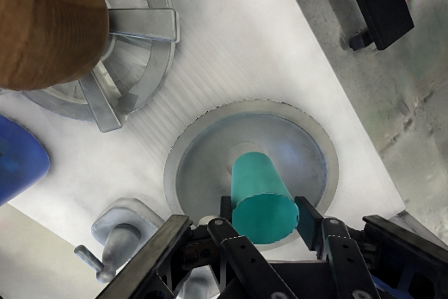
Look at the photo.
can u tell if the tap knob located at column 128, row 236 is left or right of gripper
Left.

Along the gripper's pointing direction, would the tap knob located at column 128, row 236 lie beyond a 4 centimeters advance?
Nope.

